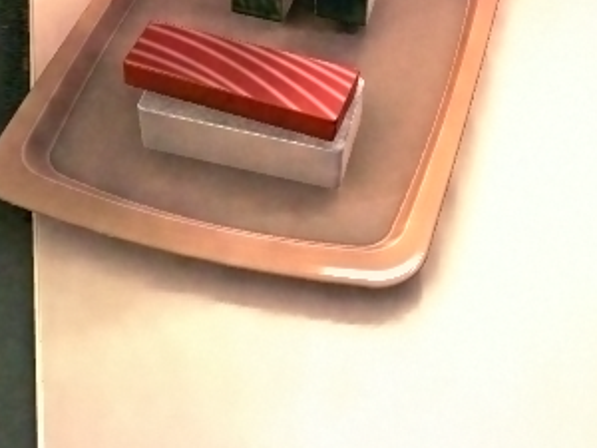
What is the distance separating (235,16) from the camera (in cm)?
41.9

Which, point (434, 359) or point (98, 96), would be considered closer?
point (434, 359)

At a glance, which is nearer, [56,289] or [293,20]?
[56,289]

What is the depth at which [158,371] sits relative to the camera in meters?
0.326

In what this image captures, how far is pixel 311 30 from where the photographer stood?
41.5cm

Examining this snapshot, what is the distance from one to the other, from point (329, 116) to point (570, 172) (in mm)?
96

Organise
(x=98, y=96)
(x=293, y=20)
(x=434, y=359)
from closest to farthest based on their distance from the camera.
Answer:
(x=434, y=359) < (x=98, y=96) < (x=293, y=20)

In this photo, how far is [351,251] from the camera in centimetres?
33.7

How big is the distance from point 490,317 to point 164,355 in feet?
0.335

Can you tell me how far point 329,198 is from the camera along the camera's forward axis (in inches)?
14.28

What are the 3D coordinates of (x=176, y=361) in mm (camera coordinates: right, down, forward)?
(-36, 41, 328)

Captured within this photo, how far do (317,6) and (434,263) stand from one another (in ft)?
0.382

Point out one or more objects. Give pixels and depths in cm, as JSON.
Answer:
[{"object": "white sushi block", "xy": [263, 140], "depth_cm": 35.5}, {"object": "red salmon topping", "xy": [237, 74], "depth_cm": 35.4}]

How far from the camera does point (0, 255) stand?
35.8cm

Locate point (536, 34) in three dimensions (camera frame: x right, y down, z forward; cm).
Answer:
(9.7, -7.7, 42.2)

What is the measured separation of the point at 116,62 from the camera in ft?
1.318

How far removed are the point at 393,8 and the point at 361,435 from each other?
0.187 metres

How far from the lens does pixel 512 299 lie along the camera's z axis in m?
0.342
